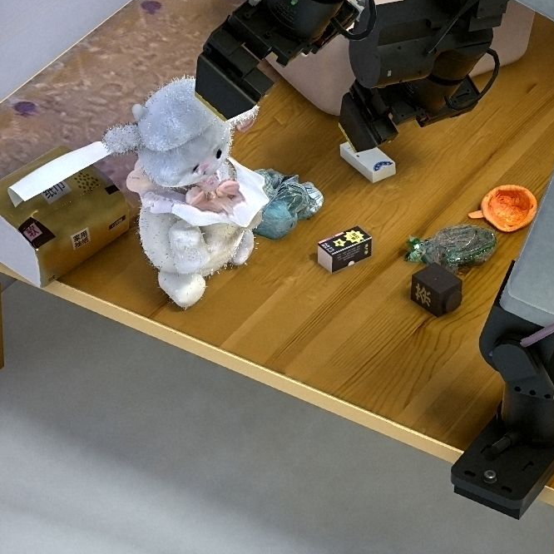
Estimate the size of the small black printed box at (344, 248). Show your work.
Real size ≈ 5.7 cm
Opposite edges: (317, 260), (372, 237)
Size in the image = √((372 - 317)² + (260 - 237)²) = 60 px
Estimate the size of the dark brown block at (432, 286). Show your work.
Real size ≈ 5.2 cm
Opposite edges: (413, 274), (459, 305)
Size in the image = √((459 - 413)² + (305 - 274)²) = 55 px
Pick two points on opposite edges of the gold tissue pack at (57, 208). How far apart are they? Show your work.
Real size ≈ 10.8 cm
Opposite edges: (30, 162), (86, 258)
Size in the image = √((86 - 30)² + (258 - 162)²) = 111 px
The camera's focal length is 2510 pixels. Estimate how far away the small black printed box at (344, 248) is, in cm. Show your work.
Depth = focal length × real size / size in the image = 2510 × 5.7 / 60 = 238.4 cm
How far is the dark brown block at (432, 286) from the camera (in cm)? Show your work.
Depth = focal length × real size / size in the image = 2510 × 5.2 / 55 = 237.3 cm
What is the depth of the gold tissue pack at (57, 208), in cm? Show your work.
Depth = focal length × real size / size in the image = 2510 × 10.8 / 111 = 244.2 cm
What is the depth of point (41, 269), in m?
2.34
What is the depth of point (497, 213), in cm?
247.3
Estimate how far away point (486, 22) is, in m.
2.28
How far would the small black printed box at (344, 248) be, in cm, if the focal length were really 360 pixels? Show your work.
Depth = focal length × real size / size in the image = 360 × 5.7 / 60 = 34.2 cm
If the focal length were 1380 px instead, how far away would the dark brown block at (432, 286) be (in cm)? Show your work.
Depth = focal length × real size / size in the image = 1380 × 5.2 / 55 = 130.5 cm
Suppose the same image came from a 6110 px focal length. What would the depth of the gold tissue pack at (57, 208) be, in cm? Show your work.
Depth = focal length × real size / size in the image = 6110 × 10.8 / 111 = 594.5 cm
